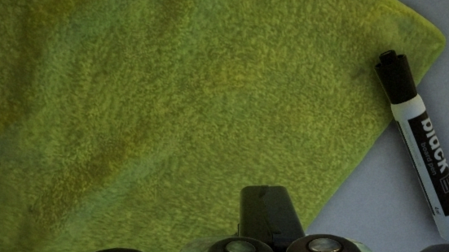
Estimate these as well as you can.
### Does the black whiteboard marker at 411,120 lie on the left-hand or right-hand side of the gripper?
Right

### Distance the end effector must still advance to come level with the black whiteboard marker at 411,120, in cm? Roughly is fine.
14 cm

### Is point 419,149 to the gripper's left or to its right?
Right

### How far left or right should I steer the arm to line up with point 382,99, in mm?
Right: 78 mm

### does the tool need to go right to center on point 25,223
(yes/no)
No

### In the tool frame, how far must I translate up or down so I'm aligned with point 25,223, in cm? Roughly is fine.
Down: 6 cm

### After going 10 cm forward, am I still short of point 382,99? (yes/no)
Yes

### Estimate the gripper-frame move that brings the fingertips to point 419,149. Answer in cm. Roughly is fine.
Right: 10 cm, down: 1 cm, forward: 14 cm

